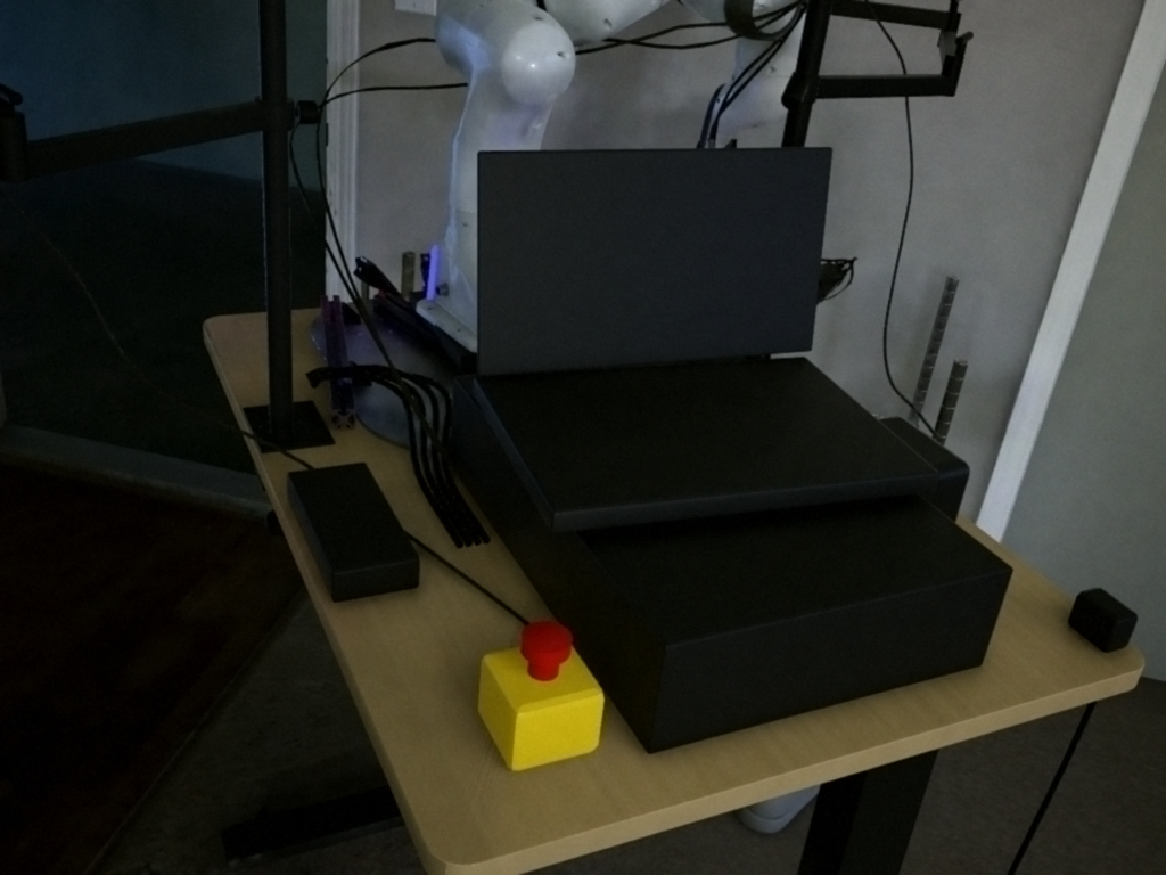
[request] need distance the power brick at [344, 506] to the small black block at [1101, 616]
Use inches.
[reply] 27.6
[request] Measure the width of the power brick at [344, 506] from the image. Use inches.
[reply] 3.3
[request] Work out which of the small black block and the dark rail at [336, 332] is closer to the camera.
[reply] small black block
